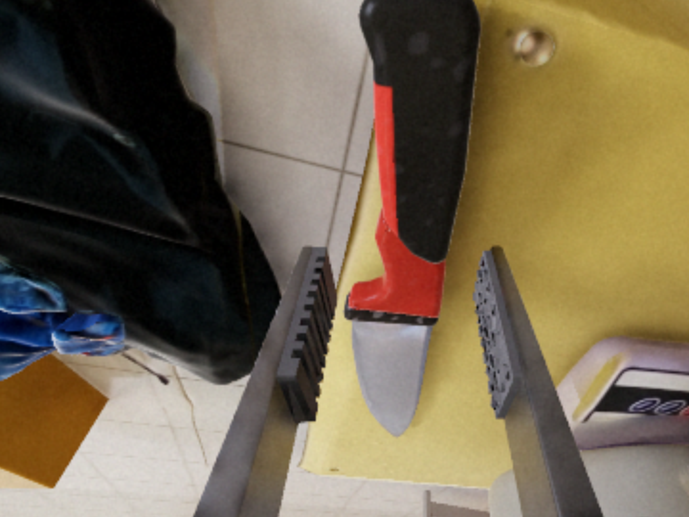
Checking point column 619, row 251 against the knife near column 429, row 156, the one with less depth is the knife near column 429, row 156.
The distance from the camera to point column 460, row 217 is 12.5 centimeters.
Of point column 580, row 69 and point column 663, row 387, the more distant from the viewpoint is point column 663, row 387.
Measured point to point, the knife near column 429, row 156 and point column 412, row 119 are 1.1 centimeters apart.
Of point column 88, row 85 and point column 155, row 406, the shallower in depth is point column 88, row 85.
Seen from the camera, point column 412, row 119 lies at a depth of 8.4 centimeters.
